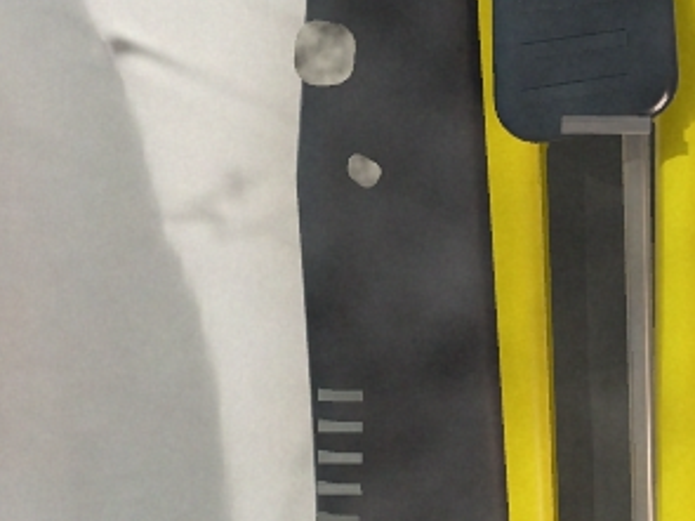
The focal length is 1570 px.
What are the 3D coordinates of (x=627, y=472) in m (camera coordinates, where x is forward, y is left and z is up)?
(0.142, -0.025, -0.019)

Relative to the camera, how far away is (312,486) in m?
0.156

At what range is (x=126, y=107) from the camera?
0.472 feet

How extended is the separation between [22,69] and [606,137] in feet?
0.174

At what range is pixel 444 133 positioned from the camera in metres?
0.126

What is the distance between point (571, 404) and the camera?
0.140 m

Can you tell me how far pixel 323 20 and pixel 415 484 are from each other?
4.1cm

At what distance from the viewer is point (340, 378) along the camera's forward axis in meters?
0.134

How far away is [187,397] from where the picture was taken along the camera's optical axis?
153 mm

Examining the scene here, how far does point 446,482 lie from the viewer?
13.6cm

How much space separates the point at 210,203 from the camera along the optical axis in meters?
0.147

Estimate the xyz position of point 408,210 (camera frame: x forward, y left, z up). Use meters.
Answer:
(0.128, -0.005, 0.004)

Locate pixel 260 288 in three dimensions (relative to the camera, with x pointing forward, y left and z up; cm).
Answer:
(14.9, 0.8, -0.3)

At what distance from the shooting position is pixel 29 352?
15.3cm
